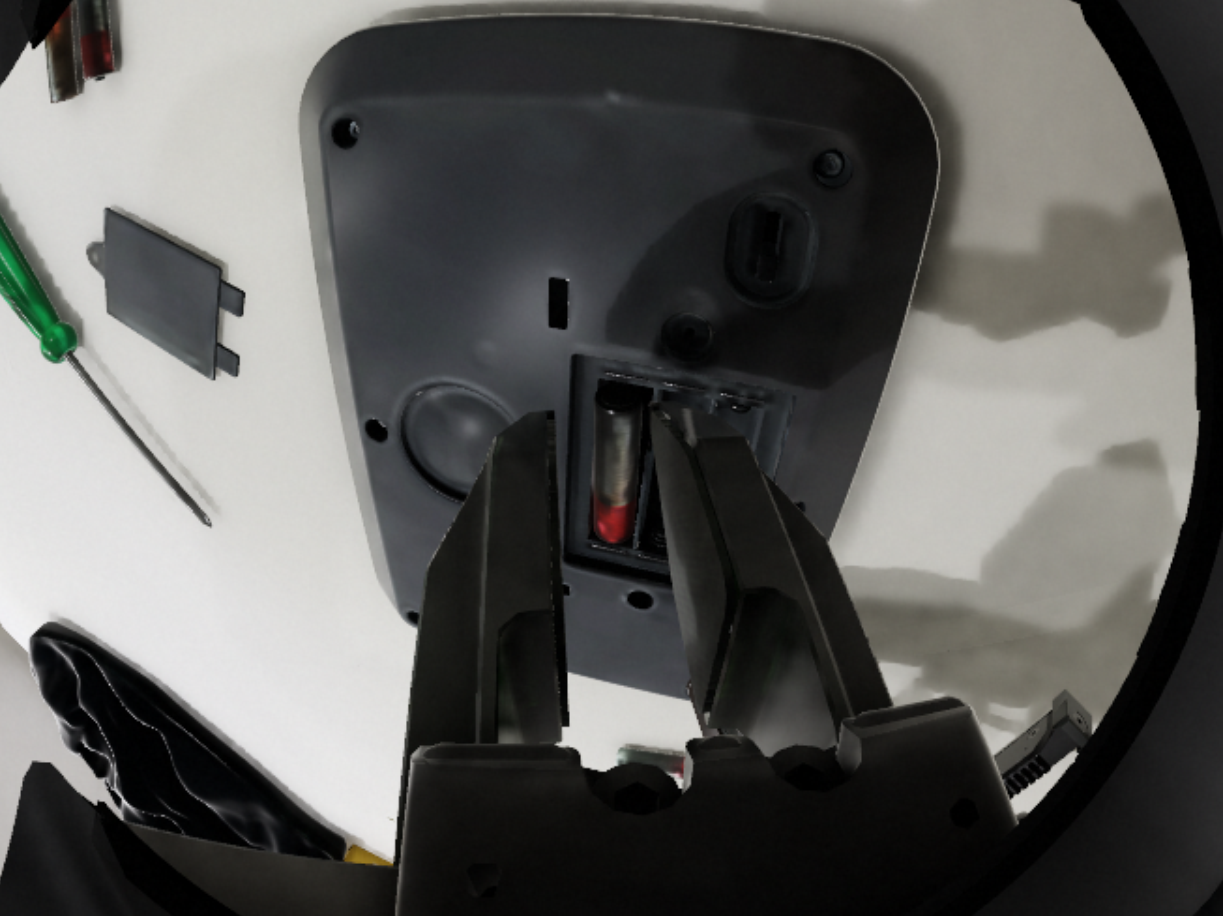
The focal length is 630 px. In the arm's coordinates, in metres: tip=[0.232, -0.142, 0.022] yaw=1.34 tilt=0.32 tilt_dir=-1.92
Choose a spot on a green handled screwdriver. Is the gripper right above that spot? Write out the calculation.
Green handled screwdriver: pixel (14, 283)
Going straight down, the gripper lands at: (629, 370)
Offset right in the image ≈ -0.252 m
Offset up in the image ≈ 0.018 m
Image right, in the arm's axes = (cos(yaw), sin(yaw)) = (cos(1.34), sin(1.34)) = (0.229, 0.973)
Image up, in the arm's axes = (-sin(yaw), cos(yaw)) = (-0.973, 0.229)
Move = offset right × image right + offset up × image up = -0.252 × (0.229, 0.973) + 0.018 × (-0.973, 0.229) = (-0.075, -0.241) m
Target = tip + move = (0.232, -0.142) + (-0.075, -0.241) = (0.157, -0.383) m
Distance to move = √((-0.075)² + (-0.241)²) = 0.252 m
Lined up (within 0.02 m)? 0.252 ≥ 0.02, so no
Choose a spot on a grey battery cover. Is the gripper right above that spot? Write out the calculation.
Grey battery cover: pixel (173, 321)
Going straight down, the gripper lands at: (629, 370)
Offset right in the image ≈ -0.156 m
Offset up in the image ≈ -0.005 m (measured in the arm's xy plane; from this camera angle, the point appears above the landing spot)
Image right, in the arm's axes = (cos(yaw), sin(yaw)) = (cos(1.34), sin(1.34)) = (0.229, 0.973)
Image up, in the arm's axes = (-sin(yaw), cos(yaw)) = (-0.973, 0.229)
Move = offset right × image right + offset up × image up = -0.156 × (0.229, 0.973) + (-0.005) × (-0.973, 0.229) = (-0.031, -0.153) m
Target = tip + move = (0.232, -0.142) + (-0.031, -0.153) = (0.201, -0.295) m
Distance to move = √((-0.031)² + (-0.153)²) = 0.156 m
Lined up (within 0.02 m)? 0.156 ≥ 0.02, so no
